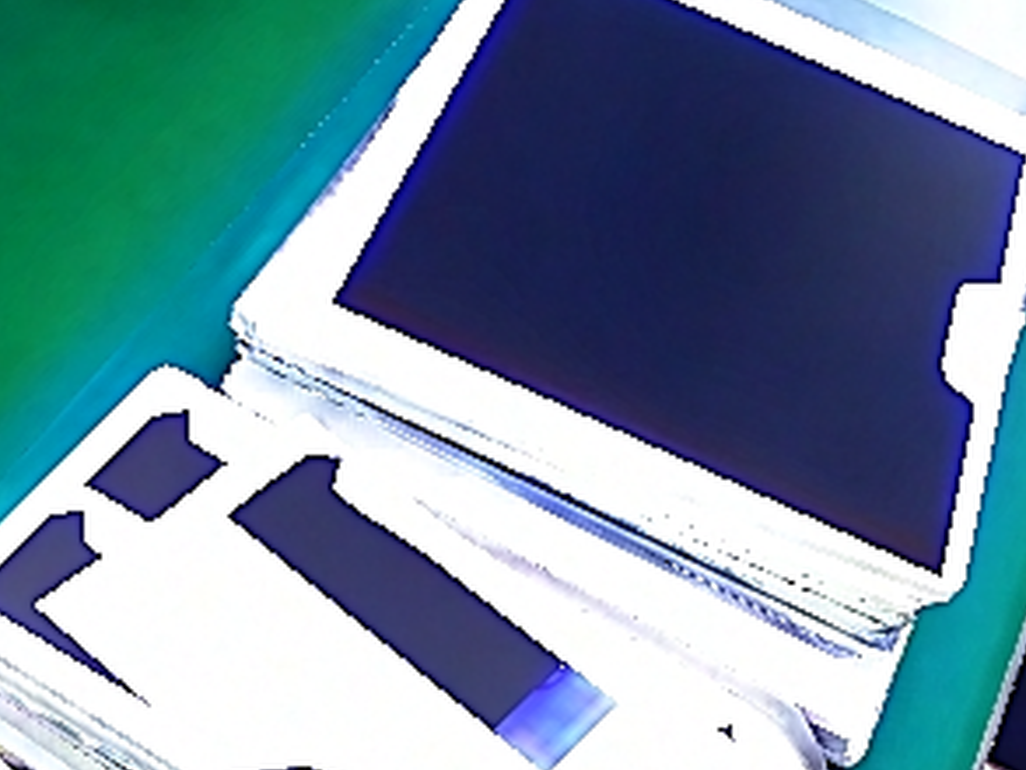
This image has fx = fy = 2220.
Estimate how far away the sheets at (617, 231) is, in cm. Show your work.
Real span ≈ 21.7 cm
Edges: (382, 114), (993, 419)
Apparent span = √((993 - 382)² + (419 - 114)²) = 683 px
Depth = focal length · real span / apparent span = 2220 · 21.7 / 683 = 70.5 cm
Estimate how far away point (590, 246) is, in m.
0.700
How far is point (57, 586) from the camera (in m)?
0.588
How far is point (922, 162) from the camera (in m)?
0.771
